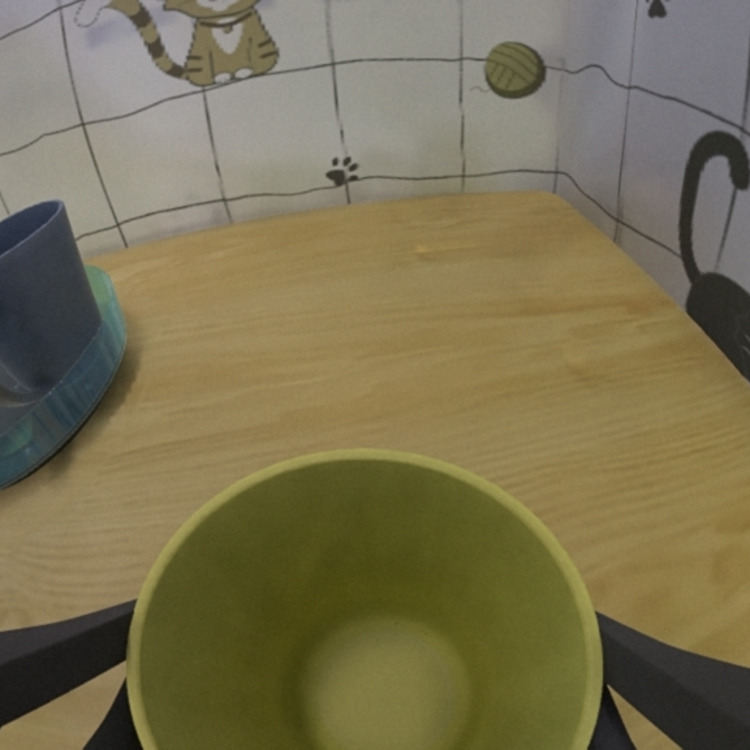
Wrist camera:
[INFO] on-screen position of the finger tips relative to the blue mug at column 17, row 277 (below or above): below
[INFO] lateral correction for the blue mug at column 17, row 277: 0.19m to the left
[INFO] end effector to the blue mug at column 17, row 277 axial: 0.10m
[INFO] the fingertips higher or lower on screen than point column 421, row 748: higher
